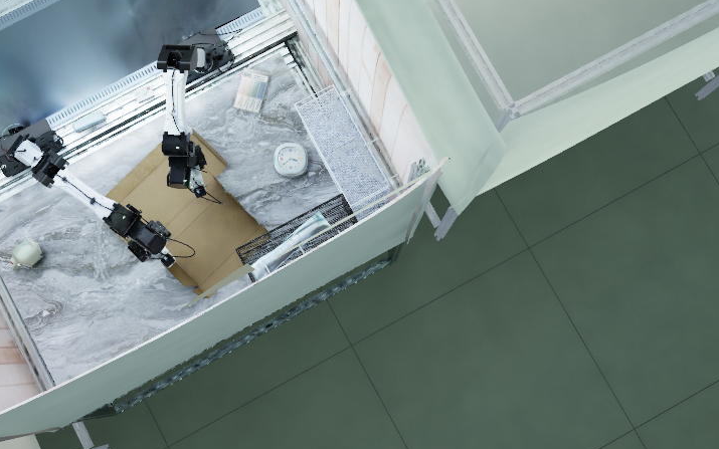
> Is the light green pencil sharpener seen at x=23, y=256 less than 5.4 m out from the lens?
a. No
b. Yes
b
> Is the black wire basket seen at x=330, y=211 less than 6 m out from the lens?
a. No
b. Yes
b
> Is the oblong case seen at x=99, y=116 less than 5 m out from the lens?
a. Yes
b. No
a
> Is the point at x=153, y=57 less than 1.3 m out from the lens?
a. No
b. Yes
a
